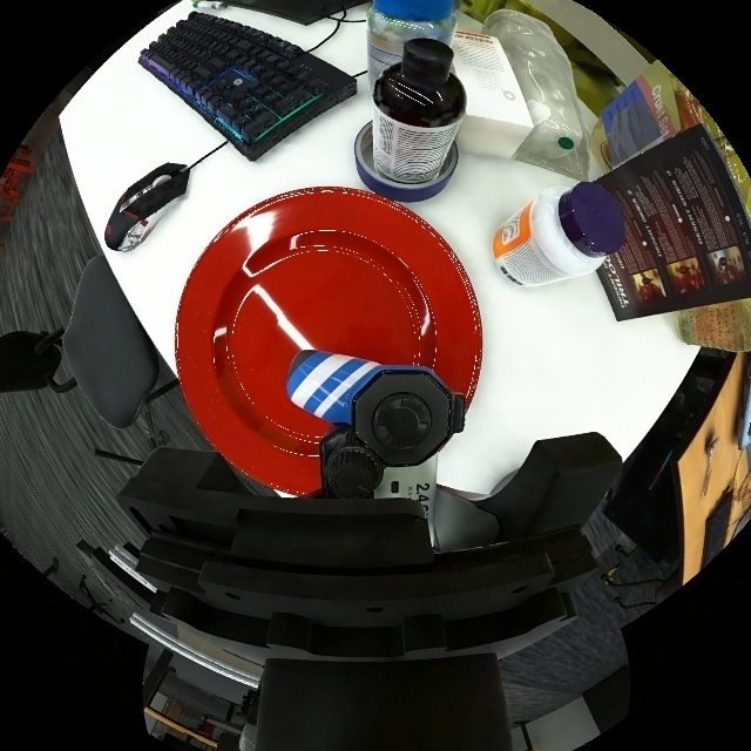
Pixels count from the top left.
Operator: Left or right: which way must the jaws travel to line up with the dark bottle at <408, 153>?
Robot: right
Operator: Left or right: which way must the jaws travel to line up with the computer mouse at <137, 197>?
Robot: left
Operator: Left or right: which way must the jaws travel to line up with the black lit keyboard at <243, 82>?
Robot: left
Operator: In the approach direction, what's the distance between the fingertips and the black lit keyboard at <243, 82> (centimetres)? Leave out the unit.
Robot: 19.4
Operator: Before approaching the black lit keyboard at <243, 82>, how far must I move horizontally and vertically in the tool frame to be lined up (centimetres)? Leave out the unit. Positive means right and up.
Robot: [-13.9, 32.6]
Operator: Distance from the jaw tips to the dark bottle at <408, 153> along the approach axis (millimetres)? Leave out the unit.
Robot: 100
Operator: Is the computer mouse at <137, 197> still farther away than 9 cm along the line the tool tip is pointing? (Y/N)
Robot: Y
